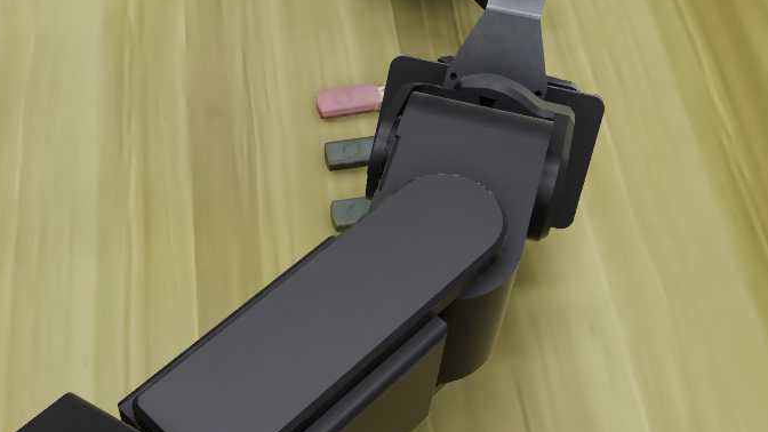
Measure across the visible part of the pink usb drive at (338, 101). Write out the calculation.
Real size ≈ 3.7 cm
Opposite edges: (316, 105), (375, 97)
Size in pixels = √((375 - 316)² + (105 - 97)²) = 60 px
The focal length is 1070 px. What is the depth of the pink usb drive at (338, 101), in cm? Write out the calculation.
Depth = focal length · real size / size in pixels = 1070 · 3.7 / 60 = 66.0 cm
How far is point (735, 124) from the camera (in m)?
0.636
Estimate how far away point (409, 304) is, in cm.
35.4
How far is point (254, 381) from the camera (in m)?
0.338
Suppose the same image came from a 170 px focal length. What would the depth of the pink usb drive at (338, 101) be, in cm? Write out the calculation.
Depth = focal length · real size / size in pixels = 170 · 3.7 / 60 = 10.5 cm
